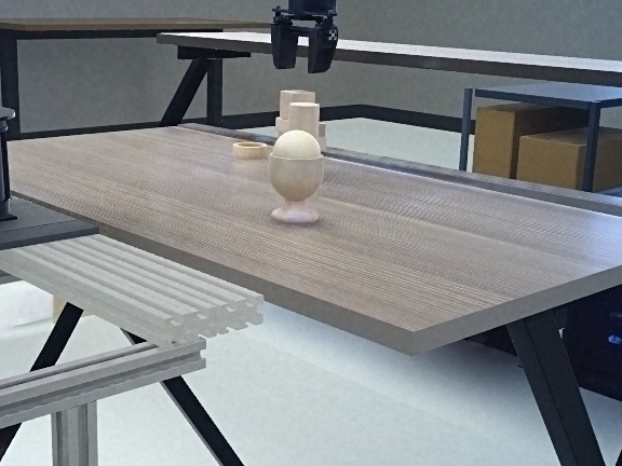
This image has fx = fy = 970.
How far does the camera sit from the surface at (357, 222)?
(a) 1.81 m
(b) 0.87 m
b

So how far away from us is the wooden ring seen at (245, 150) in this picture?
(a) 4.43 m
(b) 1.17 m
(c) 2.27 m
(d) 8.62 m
b

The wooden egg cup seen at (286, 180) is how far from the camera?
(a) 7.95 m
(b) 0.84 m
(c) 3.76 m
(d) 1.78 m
b

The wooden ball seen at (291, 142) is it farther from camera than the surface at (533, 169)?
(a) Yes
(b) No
b

